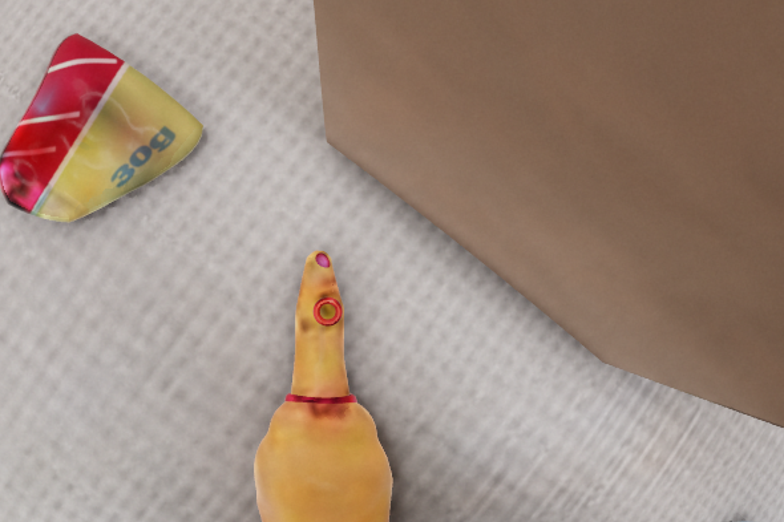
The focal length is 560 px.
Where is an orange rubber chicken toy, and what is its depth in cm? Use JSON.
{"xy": [346, 488], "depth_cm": 17.2}
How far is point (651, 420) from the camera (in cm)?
21.3
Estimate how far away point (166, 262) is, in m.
0.218
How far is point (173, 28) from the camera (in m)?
0.223
